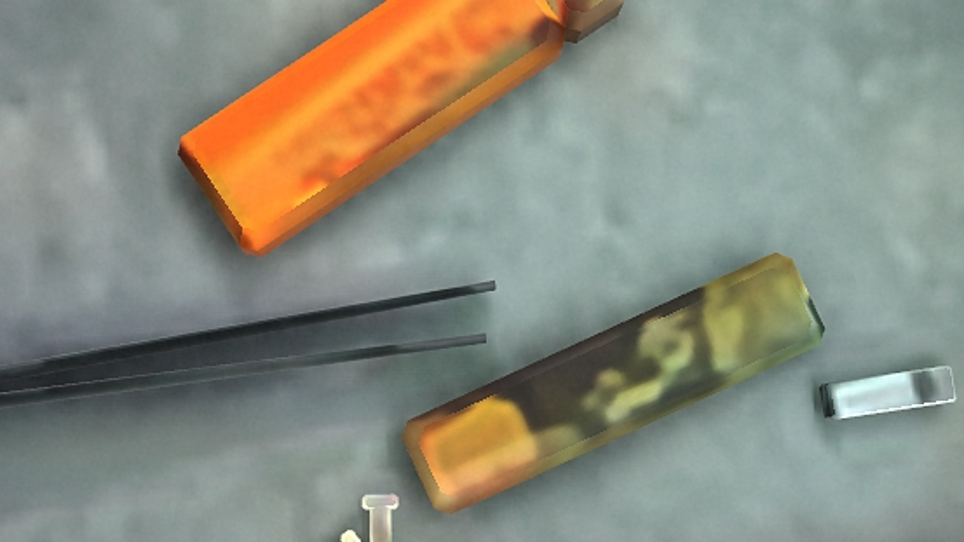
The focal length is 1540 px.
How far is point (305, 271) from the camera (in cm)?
27.9
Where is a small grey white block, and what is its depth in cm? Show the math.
Pixel: (877, 392)
Edge pixels: (821, 402), (953, 383)
Apparent size = √((953 - 821)² + (402 - 383)²) = 133 px
Real size ≈ 2.3 cm
Depth = focal length · real size / apparent size = 1540 · 2.3 / 133 = 26.6 cm
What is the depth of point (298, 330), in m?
0.279
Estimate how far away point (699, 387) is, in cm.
26.7
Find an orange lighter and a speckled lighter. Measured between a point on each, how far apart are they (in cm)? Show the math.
Orange lighter: pixel (328, 107), depth ≈ 26.9 cm
Speckled lighter: pixel (785, 323), depth ≈ 26.7 cm
Difference across the image ≈ 8.8 cm
Depth difference = 26.9 - 26.7 = 0.2 cm
Straight-line distance = √(difference across the image² + depth difference²) = √(8.8² + 0.2²) = 8.8 cm
